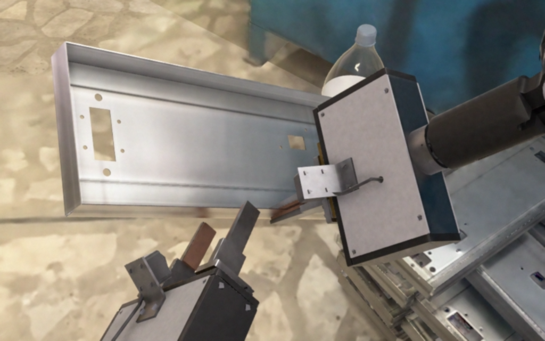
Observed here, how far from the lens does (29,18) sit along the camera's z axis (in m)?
1.493

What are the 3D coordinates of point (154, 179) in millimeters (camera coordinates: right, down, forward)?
(-101, 8, 524)

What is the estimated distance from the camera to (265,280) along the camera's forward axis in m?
1.012

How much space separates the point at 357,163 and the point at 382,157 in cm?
2.6

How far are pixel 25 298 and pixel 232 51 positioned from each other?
2.424 feet

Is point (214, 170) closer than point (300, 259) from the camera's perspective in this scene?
Yes

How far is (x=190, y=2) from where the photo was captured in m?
1.575

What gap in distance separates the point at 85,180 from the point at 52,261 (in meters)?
0.598

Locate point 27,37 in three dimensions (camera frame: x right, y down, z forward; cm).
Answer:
(-57.8, -31.4, 143.9)

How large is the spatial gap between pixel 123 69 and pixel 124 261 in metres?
0.554

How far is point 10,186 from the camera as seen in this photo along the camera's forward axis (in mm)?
1124

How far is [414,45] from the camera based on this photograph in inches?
43.02

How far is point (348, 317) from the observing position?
973 millimetres

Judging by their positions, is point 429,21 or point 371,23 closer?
point 429,21

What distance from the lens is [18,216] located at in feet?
3.538

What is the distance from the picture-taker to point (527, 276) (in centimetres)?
83.0

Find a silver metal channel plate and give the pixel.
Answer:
(166,110)

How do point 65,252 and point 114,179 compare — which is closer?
point 114,179
